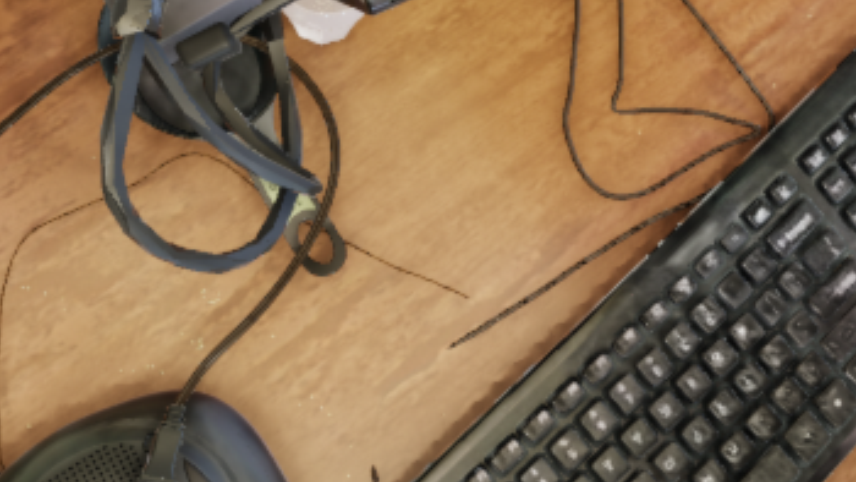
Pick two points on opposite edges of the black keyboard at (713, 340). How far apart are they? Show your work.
Real size ≈ 14.2 cm
Endpoints: (638, 264), (837, 467)
Apparent size = sqrt((837 - 638)^2 + (467 - 264)^2) = 284 px
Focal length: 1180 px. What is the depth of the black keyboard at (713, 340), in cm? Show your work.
Distance from the camera = focal length * real size / apparent size = 1180 * 14.2 / 284 = 59.0 cm
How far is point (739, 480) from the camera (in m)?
0.568
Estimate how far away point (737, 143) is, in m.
0.638
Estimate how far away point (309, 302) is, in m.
0.568
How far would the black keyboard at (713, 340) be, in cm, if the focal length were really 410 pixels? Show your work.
Distance from the camera = focal length * real size / apparent size = 410 * 14.2 / 284 = 20.5 cm
